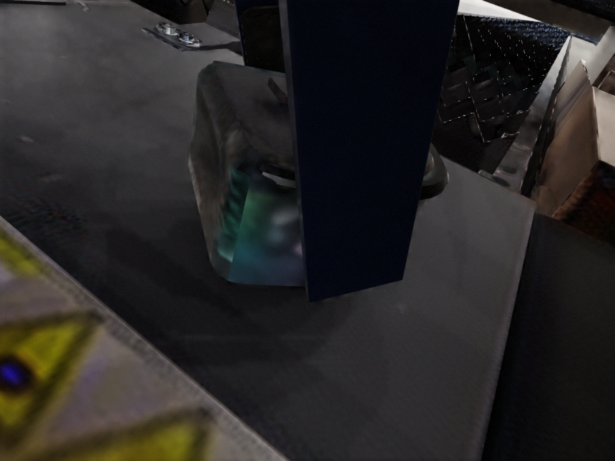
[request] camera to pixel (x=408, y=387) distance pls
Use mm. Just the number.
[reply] 123
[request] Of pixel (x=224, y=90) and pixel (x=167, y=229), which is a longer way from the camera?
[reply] pixel (x=167, y=229)
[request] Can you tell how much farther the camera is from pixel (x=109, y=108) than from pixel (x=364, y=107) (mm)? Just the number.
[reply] 141
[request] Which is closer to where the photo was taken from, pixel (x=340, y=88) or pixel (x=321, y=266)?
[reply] pixel (x=340, y=88)
